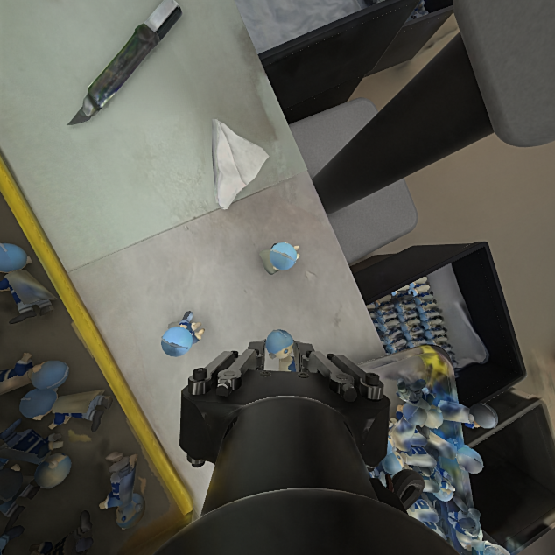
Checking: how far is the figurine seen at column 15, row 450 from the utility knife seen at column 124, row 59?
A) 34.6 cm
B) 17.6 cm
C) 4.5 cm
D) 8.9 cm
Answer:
A
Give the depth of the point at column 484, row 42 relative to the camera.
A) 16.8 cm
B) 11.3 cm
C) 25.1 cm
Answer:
C
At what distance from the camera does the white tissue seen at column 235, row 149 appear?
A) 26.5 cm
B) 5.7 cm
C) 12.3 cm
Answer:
A
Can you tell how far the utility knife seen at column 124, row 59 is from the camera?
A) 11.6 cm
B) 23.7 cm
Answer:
B
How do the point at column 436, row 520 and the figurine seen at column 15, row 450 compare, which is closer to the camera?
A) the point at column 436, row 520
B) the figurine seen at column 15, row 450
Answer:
B
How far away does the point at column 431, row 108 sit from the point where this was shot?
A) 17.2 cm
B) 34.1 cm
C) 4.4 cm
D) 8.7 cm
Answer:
B
